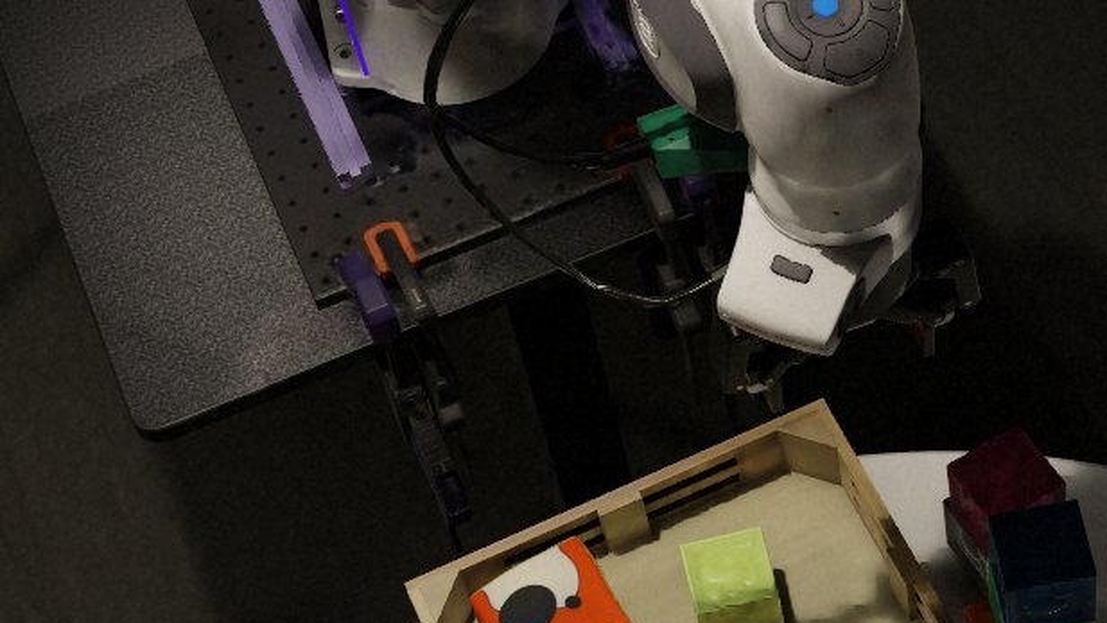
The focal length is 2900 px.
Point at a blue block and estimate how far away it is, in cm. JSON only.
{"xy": [1041, 550], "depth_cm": 169.8}
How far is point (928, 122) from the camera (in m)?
3.022
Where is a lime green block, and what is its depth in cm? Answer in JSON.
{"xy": [731, 582], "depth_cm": 183.1}
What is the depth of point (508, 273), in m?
2.016
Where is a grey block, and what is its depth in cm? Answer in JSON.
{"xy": [973, 562], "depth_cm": 186.1}
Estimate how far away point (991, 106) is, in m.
3.023
